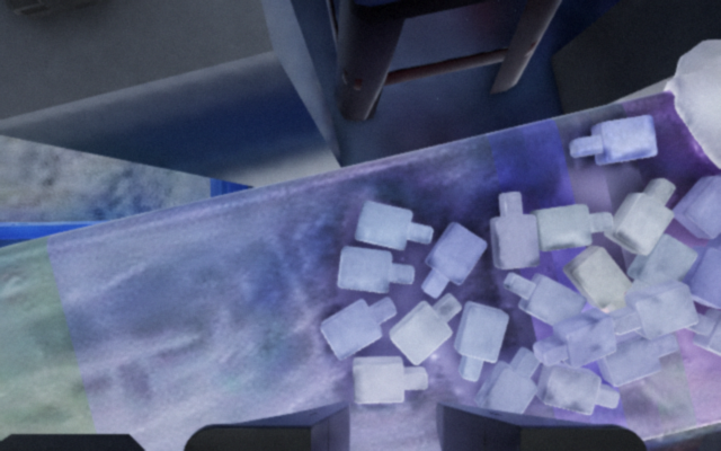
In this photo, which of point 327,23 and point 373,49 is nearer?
point 373,49

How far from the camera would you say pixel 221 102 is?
0.850 ft

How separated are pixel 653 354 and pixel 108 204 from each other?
86.2cm

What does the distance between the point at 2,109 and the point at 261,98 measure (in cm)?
12.2

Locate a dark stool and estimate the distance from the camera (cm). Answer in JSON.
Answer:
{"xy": [368, 50], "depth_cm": 67.6}

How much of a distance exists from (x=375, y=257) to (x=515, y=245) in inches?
2.30

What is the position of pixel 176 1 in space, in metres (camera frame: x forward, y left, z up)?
(0.204, 0.080, 0.098)

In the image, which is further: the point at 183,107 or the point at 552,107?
the point at 552,107

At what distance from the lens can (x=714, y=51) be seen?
0.716 ft

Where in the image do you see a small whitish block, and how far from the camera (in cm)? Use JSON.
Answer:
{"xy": [420, 328], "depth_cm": 19.6}

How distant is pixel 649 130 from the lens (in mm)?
192

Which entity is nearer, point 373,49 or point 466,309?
point 466,309

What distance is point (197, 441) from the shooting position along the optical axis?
105mm

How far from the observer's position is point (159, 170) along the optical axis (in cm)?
82.4

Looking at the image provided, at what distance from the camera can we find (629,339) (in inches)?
7.71

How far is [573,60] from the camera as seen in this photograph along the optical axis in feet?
2.939

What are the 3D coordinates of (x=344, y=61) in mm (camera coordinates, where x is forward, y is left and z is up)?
(760, 27, 267)

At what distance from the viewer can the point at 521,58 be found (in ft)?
2.693

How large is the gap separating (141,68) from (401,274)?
0.475ft
